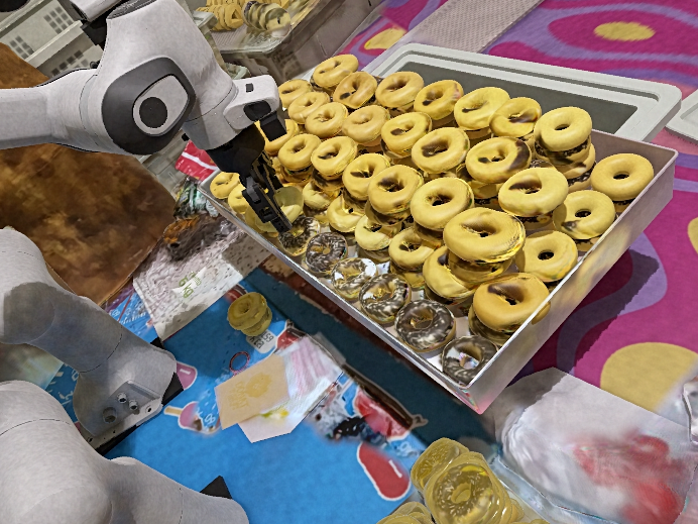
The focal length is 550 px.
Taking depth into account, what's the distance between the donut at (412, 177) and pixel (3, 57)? 91.4 cm.
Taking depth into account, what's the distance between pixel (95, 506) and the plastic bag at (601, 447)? 56.6 cm.
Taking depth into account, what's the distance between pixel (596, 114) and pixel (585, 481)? 57.0 cm.
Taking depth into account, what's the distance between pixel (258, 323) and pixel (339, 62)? 50.9 cm.
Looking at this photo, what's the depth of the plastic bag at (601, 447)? 66.3 cm.
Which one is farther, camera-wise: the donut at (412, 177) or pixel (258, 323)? Pixel (258, 323).
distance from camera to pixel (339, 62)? 100.6 cm.
